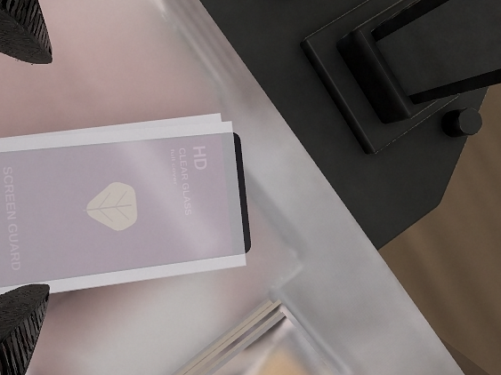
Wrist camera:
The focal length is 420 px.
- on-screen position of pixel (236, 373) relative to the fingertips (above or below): Below
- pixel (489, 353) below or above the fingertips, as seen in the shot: Below
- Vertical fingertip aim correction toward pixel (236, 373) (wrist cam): Down
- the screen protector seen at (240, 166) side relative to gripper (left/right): Right
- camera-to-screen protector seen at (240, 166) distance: 25.3 centimeters
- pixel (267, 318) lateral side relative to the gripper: Right
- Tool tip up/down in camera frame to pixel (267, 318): Down
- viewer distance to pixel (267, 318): 26.3 centimeters
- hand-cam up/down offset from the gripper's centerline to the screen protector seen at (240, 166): 0.3 centimeters up
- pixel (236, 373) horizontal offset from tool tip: 8.0 centimeters right
